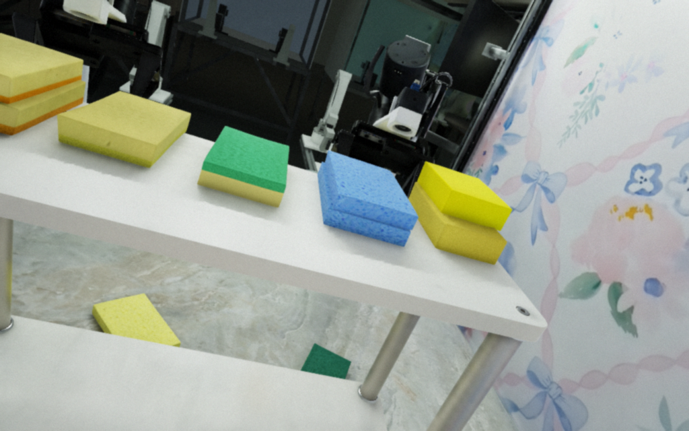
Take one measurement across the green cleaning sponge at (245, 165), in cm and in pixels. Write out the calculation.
Real span ~ 6.6 cm
Opposite edges: (207, 154), (286, 177)
Span in pixels = sqrt((286 - 207)**2 + (177 - 154)**2) = 82 px
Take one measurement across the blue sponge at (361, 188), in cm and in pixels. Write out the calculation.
Real span ~ 8.2 cm
Opposite edges: (328, 178), (412, 205)
Span in pixels = sqrt((412 - 328)**2 + (205 - 178)**2) = 88 px
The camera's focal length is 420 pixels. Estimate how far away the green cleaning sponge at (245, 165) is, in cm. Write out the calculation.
Distance = focal length * real span / span in pixels = 420 * 6.6 / 82 = 33.8 cm
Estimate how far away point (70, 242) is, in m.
0.74
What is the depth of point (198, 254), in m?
0.27
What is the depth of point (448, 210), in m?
0.41
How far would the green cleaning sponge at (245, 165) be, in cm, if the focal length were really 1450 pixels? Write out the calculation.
Distance = focal length * real span / span in pixels = 1450 * 6.6 / 82 = 116.7 cm
